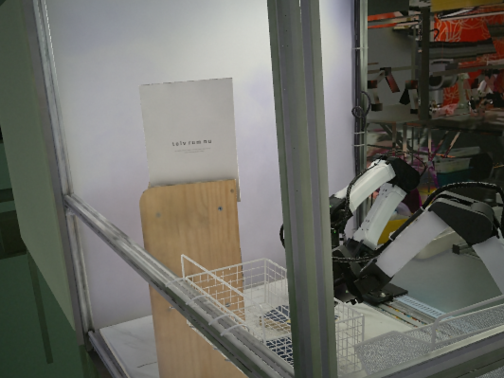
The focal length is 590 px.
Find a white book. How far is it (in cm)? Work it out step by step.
Pixel: (195, 110)
Edge pixels: (185, 81), (192, 181)
Apparent size = sqrt((192 - 185)^2 + (181 - 81)^2) = 100 px
Physical size ≈ 19.8 cm
Distance from the camera = focal length * physical size / apparent size = 590 * 19.8 / 100 = 116.8 cm
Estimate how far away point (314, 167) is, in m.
0.492
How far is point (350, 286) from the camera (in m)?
1.347
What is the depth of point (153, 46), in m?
1.623
